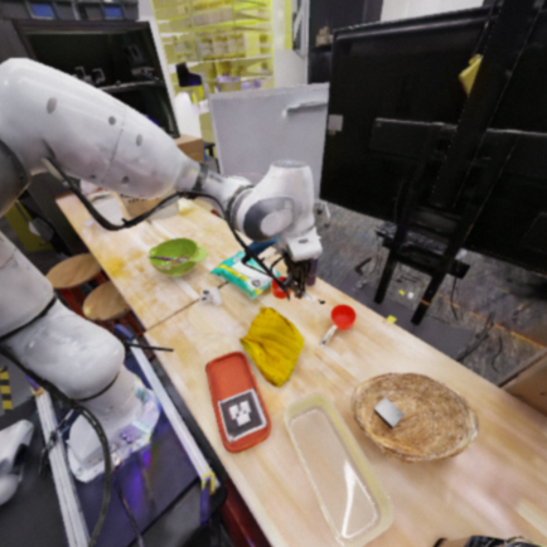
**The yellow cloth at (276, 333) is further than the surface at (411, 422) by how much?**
146 millimeters

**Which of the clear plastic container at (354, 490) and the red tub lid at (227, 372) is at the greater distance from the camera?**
The red tub lid

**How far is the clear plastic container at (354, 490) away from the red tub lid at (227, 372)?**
375 millimeters

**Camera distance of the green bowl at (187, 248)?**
1078 millimeters

